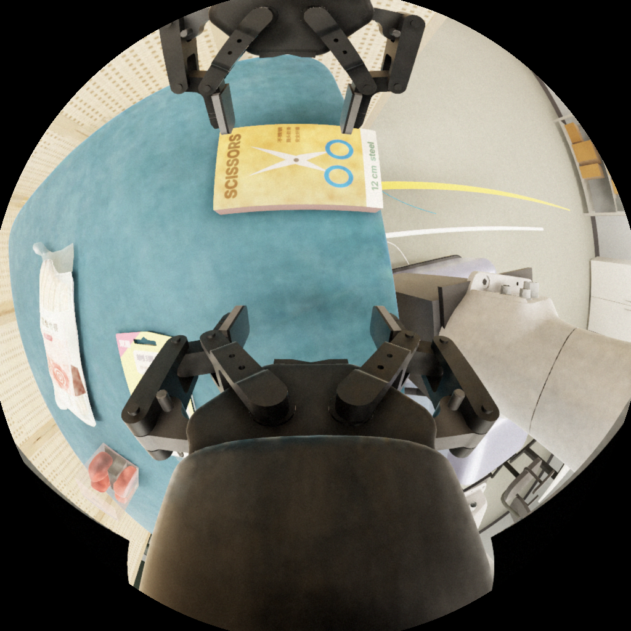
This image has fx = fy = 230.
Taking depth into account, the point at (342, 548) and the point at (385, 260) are 223 mm apart.
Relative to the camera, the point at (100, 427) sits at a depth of 221 mm.
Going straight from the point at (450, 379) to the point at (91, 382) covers 416 mm.
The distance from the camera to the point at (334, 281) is 212 mm.
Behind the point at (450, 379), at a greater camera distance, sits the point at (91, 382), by 124 mm.
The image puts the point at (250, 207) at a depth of 177 mm.
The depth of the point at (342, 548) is 15 mm.
